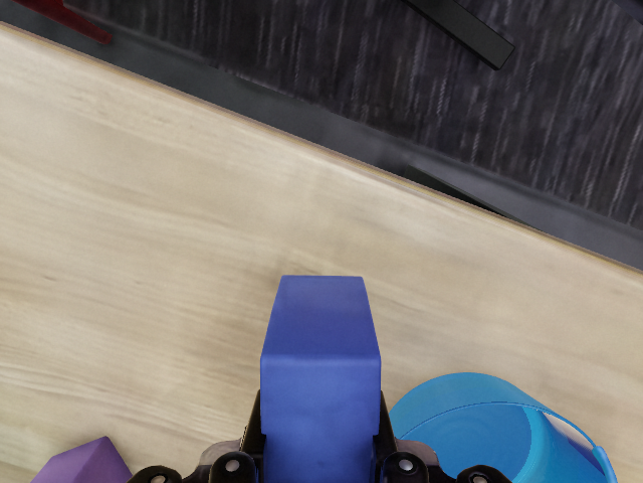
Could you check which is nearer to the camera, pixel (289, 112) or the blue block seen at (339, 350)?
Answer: blue block seen at (339, 350)
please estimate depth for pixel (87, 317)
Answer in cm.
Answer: 25.3
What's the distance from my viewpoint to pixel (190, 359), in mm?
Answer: 259
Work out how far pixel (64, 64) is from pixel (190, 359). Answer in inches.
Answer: 6.4
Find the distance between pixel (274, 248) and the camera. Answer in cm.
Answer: 24.3
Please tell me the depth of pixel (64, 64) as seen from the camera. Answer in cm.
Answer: 22.0
